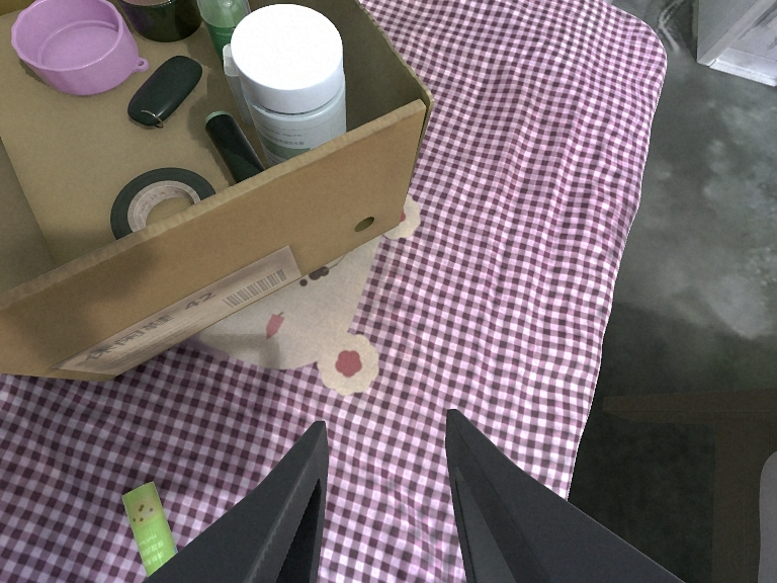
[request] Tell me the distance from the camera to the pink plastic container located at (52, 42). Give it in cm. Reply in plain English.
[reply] The pink plastic container located at (52, 42) sits 27.9 cm from the camera.
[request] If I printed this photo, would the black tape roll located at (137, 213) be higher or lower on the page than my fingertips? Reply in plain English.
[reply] The black tape roll located at (137, 213) is higher in the photo.
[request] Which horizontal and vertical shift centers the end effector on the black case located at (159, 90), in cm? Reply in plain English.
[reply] Before approaching the black case, the arm must first move 14.8 cm to the left and 9.9 cm up.
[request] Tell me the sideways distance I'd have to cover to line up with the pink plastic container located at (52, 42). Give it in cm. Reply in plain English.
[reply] The TCP must translate sideways to align with the pink plastic container located at (52, 42), by 23.5 cm to the left.
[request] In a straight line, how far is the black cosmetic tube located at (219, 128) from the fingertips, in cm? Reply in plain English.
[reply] The gap between the jaw tips and the black cosmetic tube located at (219, 128) is about 22.7 cm.
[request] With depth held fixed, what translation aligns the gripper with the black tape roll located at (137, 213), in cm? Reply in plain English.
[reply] To line the gripper up with the black tape roll, it should move 15.0 cm to the left and 2.8 cm up.
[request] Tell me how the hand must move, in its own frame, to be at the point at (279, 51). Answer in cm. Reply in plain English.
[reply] In the end effector's own frame, reaching the point at (279, 51) takes a move of 4.4 cm to the left, 10.9 cm up and 11.6 cm forward.
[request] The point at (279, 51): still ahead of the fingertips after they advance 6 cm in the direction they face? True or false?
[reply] True.
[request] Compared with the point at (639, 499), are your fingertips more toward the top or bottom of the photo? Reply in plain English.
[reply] The fingertips are nearer the top of the photo than the point at (639, 499).
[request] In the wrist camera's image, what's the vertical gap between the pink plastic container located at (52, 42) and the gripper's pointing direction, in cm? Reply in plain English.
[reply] From the hand camera's perspective, the pink plastic container located at (52, 42) is offset from the gripper centerline by 13.2 cm up.
